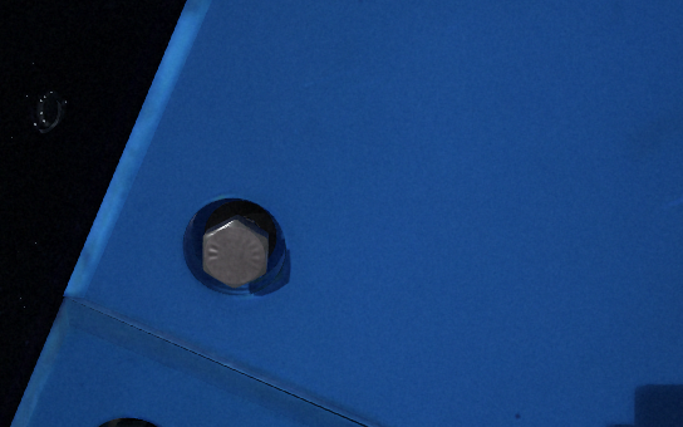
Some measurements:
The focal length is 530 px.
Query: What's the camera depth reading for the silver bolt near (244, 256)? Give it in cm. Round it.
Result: It's roughly 19 cm from the lens.
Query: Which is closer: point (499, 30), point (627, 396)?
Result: Pretty sure it's point (499, 30).
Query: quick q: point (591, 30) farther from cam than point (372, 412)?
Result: No
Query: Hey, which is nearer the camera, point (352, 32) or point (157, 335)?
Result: Point (352, 32), I think.
